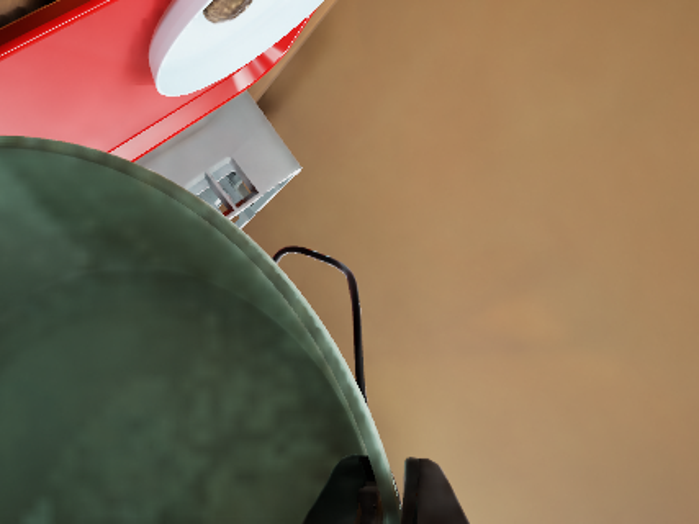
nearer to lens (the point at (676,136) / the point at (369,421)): The point at (369,421)
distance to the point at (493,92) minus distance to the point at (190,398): 55.8 centimeters
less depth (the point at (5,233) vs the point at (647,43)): The point at (5,233)
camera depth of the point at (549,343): 83.8 centimeters
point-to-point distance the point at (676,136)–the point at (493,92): 16.4 centimeters
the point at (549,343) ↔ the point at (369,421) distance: 78.8 centimeters
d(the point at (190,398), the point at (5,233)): 4.2 centimeters
